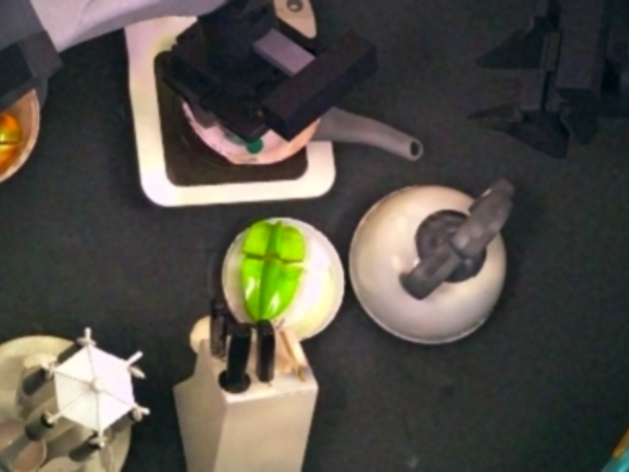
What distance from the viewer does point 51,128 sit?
229.6cm

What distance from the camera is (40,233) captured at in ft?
7.465

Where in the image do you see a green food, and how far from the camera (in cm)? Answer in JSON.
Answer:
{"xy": [257, 277], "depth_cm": 228.8}

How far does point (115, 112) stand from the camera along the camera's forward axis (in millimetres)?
2314

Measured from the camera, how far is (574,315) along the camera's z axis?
238.9 centimetres

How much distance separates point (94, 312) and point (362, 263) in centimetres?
21.2

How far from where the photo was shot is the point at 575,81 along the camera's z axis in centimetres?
204.5

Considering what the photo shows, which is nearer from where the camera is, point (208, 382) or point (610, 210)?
point (208, 382)

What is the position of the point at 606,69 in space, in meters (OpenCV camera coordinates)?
(0.206, -0.117, 2.100)

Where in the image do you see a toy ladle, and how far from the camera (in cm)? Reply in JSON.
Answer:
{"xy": [7, 443], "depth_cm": 219.4}

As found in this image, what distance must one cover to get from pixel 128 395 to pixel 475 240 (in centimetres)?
32.3

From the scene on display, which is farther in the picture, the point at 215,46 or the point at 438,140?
the point at 438,140

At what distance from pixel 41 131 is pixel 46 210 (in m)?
0.062

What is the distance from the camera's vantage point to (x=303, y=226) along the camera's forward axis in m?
2.324

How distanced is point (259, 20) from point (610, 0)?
0.250 meters

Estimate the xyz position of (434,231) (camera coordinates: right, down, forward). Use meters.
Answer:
(0.092, -0.003, 2.281)

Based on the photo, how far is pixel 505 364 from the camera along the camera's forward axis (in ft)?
7.751

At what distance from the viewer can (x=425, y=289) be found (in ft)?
7.374
